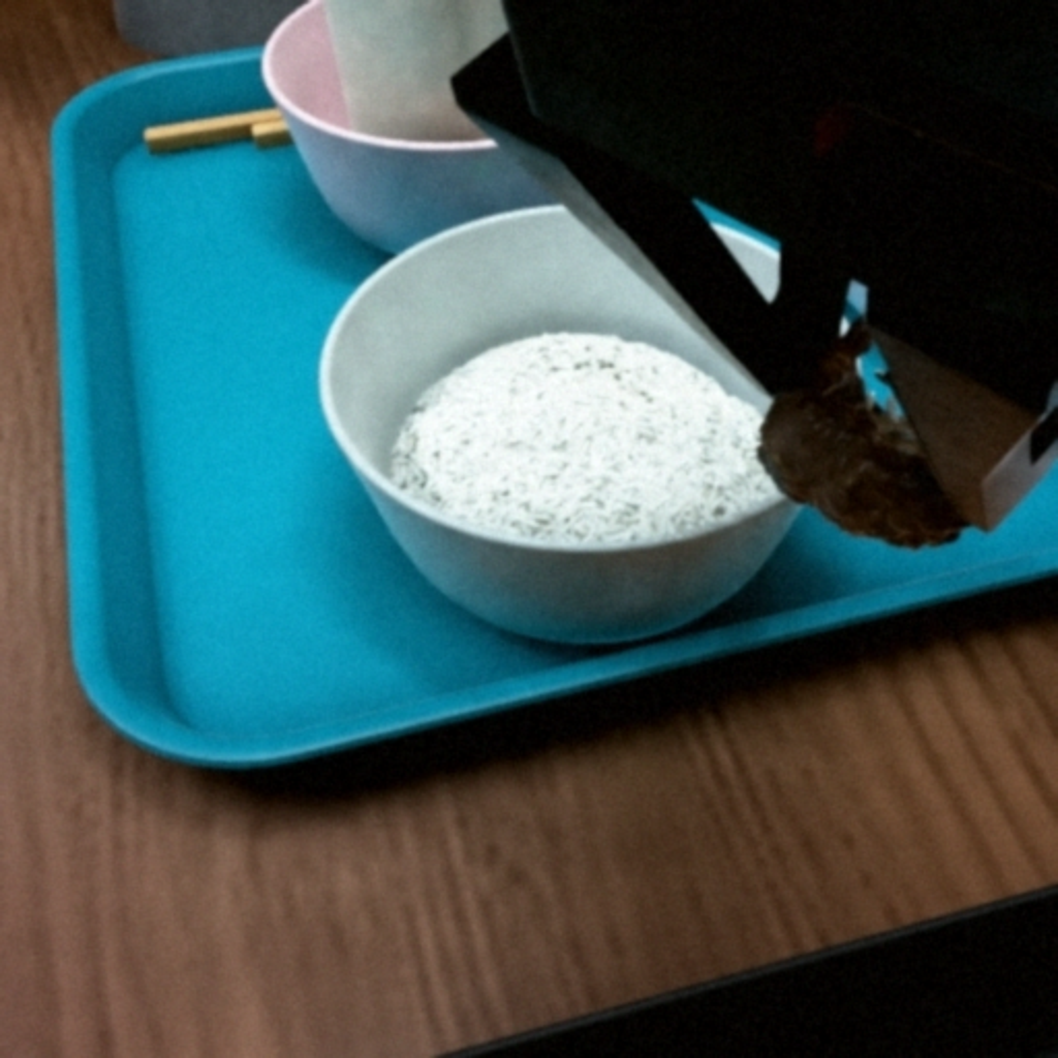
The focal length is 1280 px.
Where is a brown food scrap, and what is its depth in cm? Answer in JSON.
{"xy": [821, 401], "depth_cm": 19.3}
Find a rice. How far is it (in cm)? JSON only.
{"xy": [563, 426], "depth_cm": 29.4}
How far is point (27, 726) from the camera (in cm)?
28.1
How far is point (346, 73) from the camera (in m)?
0.359
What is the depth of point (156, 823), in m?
0.263
